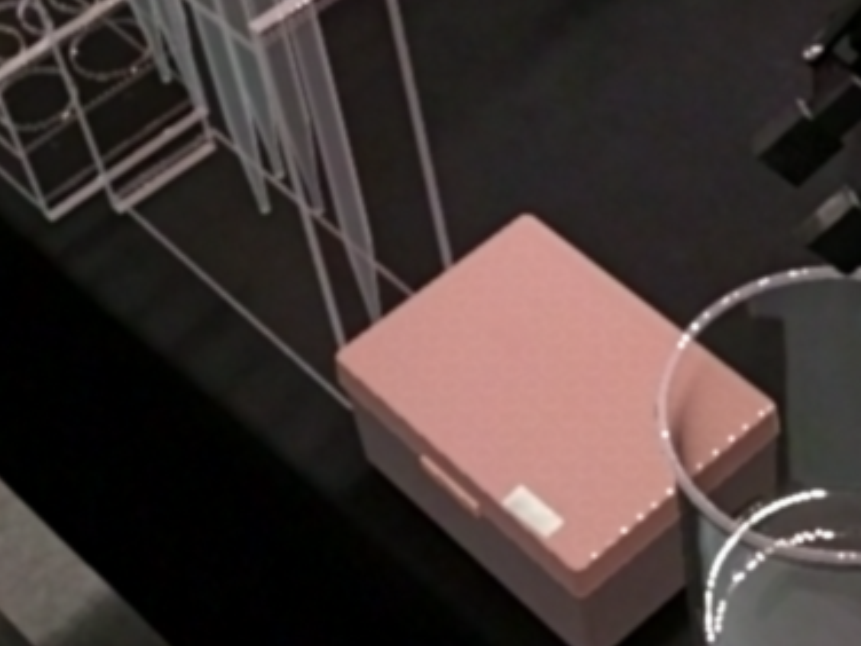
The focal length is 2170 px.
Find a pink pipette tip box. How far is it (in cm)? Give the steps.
Pixel: (566, 415)
Opposite edges: (451, 534), (656, 311)
Span in pixels = √((656 - 451)² + (534 - 311)²) = 303 px
True span ≈ 9.6 cm
Distance from the camera = focal length × true span / span in pixels = 2170 × 9.6 / 303 = 68.8 cm
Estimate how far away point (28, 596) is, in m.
1.586
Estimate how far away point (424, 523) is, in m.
0.702
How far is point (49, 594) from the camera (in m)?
1.585
